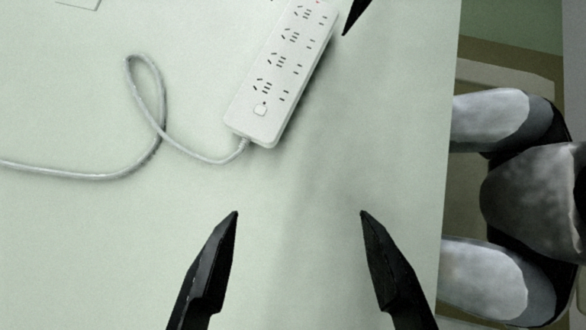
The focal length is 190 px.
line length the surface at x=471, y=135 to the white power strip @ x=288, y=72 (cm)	28.9
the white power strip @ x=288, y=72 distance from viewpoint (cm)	23.8
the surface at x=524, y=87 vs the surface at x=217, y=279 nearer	surface at x=217, y=279
